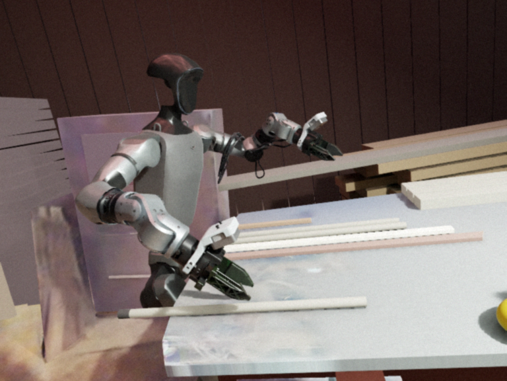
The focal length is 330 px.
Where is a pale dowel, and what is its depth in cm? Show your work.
Position in the image: (276, 306)
Endpoints: (117, 313), (366, 301)
Span in pixels = √((366 - 117)² + (313 - 301)²) = 249 px
Physical span ≈ 43.0 cm
Depth = focal length · physical span / span in pixels = 330 · 43.0 / 249 = 57.0 cm
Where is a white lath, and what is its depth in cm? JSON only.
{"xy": [341, 238], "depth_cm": 74.4}
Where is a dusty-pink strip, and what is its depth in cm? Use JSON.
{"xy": [478, 235], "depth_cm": 66.1}
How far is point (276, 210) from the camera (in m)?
1.044
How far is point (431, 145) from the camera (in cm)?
152.7
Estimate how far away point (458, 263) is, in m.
0.593
